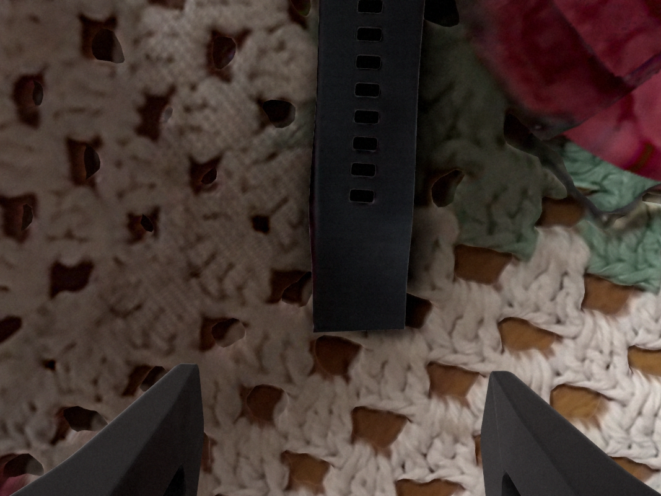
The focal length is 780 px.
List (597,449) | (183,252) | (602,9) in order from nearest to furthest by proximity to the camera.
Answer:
(597,449) < (602,9) < (183,252)

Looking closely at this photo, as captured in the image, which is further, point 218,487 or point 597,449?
point 218,487

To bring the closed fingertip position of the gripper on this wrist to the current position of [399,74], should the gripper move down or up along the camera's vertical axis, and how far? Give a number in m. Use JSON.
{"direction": "up", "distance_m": 0.056}

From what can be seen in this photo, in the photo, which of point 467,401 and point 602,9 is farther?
point 467,401

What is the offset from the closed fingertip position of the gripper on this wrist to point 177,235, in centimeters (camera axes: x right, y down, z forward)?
(-3.5, -2.5, 5.3)

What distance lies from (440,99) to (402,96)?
18 mm

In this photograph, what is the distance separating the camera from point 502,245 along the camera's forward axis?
0.168 m

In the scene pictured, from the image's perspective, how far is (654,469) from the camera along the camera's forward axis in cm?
17.7

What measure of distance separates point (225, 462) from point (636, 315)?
98 millimetres

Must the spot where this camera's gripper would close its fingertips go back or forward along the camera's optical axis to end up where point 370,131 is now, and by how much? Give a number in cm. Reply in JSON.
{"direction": "forward", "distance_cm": 3.4}

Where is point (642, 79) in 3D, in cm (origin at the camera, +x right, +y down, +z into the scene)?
(6.1, -3.3, 15.1)

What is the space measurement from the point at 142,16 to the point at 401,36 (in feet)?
0.184

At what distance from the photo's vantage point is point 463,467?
6.97 inches

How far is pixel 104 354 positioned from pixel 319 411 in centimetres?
5.0

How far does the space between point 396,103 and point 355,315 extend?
0.046m

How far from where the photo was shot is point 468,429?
17.5 centimetres

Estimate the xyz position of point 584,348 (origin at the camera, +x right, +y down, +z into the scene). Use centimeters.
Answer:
(5.6, 2.2, 17.2)

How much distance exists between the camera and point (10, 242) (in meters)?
0.171

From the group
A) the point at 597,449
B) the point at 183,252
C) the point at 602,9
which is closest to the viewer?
the point at 597,449

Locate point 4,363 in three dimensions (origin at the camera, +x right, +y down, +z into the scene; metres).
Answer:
(-0.074, 0.026, 0.175)

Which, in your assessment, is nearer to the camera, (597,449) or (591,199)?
(597,449)

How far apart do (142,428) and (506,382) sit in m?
0.049

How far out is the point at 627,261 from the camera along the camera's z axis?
0.167 metres

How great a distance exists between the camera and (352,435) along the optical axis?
0.180 m

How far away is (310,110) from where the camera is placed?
6.51 inches

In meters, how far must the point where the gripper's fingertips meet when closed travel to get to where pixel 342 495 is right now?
0.072

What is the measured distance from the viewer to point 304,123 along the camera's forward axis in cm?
16.6
